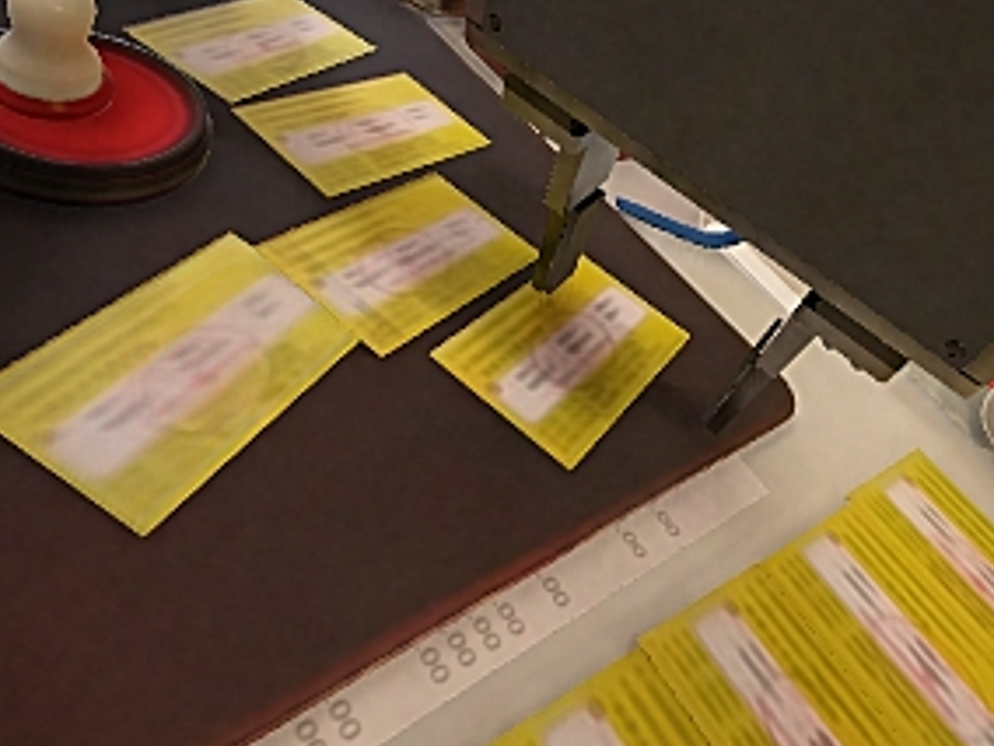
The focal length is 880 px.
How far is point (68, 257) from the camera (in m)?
0.238
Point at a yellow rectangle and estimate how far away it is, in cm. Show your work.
Location: (589, 358)
Opposite edges: (504, 298), (629, 405)
Span in the image = √((629 − 504)² + (405 − 298)²) = 165 px
Actual span ≈ 5.4 cm
Distance = focal length × actual span ÷ span in the image = 880 × 5.4 ÷ 165 = 28.8 cm
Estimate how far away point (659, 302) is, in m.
0.330
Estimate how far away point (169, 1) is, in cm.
35.6
